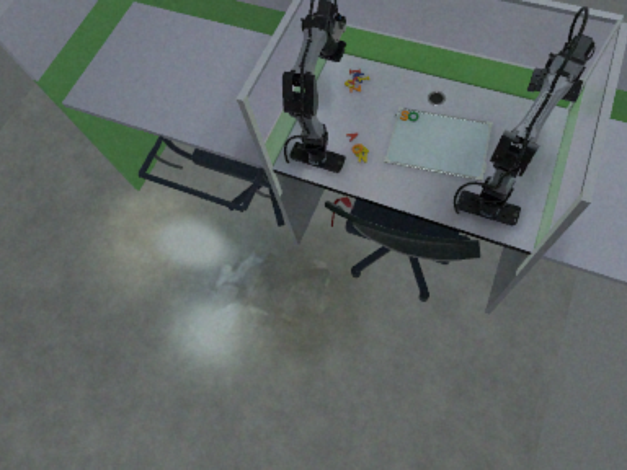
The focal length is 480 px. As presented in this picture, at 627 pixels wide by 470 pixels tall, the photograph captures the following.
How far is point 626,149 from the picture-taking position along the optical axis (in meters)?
1.66

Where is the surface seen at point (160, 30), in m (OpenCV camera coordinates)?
(-0.661, -0.889, 2.115)

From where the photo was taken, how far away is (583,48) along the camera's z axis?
1205 mm

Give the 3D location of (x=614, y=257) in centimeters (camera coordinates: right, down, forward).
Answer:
(95.6, 7.0, 151.8)

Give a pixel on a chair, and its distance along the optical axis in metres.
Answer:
(431, 240), 1.543 metres

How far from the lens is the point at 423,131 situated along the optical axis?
176.9cm

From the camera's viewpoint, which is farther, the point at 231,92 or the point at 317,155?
the point at 231,92

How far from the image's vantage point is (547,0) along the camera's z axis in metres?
1.44

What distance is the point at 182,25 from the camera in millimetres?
2114

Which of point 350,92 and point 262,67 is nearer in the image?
point 262,67

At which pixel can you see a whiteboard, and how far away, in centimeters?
(443, 149), 173.1 centimeters

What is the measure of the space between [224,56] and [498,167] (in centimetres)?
125.9

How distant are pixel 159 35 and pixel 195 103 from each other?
0.43 meters

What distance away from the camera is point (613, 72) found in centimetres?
131.7

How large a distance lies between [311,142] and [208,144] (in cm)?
43.9

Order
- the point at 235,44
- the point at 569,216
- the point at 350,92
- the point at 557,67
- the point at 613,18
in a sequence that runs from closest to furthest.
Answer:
the point at 557,67 → the point at 569,216 → the point at 613,18 → the point at 350,92 → the point at 235,44

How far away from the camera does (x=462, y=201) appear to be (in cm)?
161.8

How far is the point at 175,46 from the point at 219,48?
0.20 metres

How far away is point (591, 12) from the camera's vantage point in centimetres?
140.6
